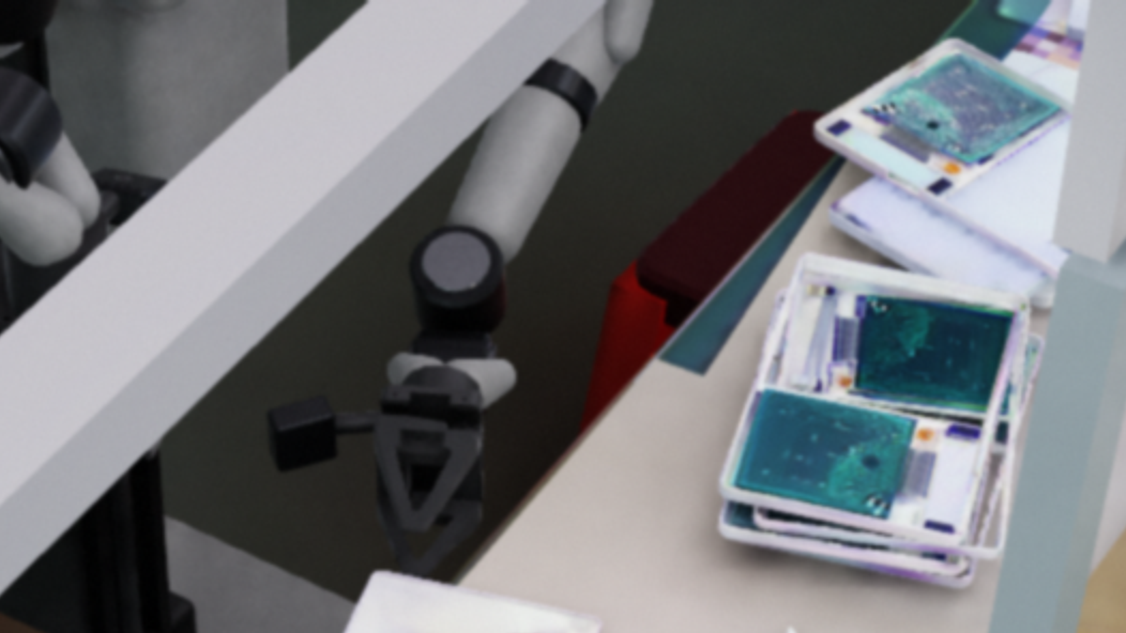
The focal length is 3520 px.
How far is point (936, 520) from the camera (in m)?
2.18
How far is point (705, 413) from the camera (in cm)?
234.0
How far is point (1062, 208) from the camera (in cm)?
165.0
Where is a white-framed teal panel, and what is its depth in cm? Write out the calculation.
Location: (863, 458)
Opposite edges: (760, 364), (994, 431)
Apparent size = sqrt((994 - 760)^2 + (431 - 364)^2) = 243 px
True size ≈ 15.8 cm
Depth = focal length * true size / apparent size = 3520 * 15.8 / 243 = 228.9 cm
